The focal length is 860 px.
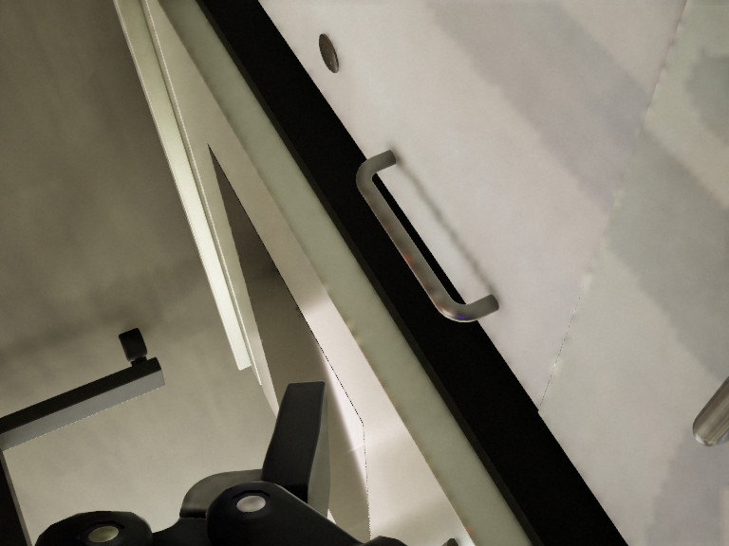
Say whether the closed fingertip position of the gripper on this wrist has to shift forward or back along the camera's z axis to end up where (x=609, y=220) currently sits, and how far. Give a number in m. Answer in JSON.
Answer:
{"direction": "forward", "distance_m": 0.108}

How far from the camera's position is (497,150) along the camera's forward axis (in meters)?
0.34

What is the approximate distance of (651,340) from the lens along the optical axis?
0.29 metres

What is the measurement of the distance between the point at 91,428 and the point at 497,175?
135.4 centimetres

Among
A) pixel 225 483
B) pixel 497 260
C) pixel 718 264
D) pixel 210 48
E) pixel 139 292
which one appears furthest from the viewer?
pixel 139 292

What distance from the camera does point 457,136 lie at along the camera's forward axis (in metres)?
0.37

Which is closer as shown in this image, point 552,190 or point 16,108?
point 552,190

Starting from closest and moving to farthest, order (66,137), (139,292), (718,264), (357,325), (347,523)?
(718,264) → (357,325) → (347,523) → (66,137) → (139,292)

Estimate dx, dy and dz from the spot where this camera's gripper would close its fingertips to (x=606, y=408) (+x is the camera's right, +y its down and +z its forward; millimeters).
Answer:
(61, 29, 169)

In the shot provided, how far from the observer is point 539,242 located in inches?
13.24

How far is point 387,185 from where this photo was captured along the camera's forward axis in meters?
0.48

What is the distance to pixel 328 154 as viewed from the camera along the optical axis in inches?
20.32

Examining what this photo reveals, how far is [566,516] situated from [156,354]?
3.773 feet

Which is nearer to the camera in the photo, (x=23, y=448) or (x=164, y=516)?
(x=23, y=448)

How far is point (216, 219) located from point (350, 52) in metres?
0.42

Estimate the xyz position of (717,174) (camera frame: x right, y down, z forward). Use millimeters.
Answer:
(91, -25, 221)

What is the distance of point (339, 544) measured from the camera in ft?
0.34

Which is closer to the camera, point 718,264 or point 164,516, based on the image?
point 718,264

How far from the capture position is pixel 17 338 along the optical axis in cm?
124.9

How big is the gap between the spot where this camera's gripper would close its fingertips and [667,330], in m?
0.12

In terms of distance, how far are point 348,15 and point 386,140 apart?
6.7cm

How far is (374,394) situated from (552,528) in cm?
12.0

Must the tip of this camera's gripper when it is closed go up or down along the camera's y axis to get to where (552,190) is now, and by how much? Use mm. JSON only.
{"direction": "up", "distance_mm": 55}

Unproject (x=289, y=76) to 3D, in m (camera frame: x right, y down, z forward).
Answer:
(-0.049, -0.127, 0.552)

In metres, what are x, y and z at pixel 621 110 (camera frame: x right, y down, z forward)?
(0.075, -0.048, 0.250)

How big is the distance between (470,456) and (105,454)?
4.488 ft

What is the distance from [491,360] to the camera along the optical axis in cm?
44.0
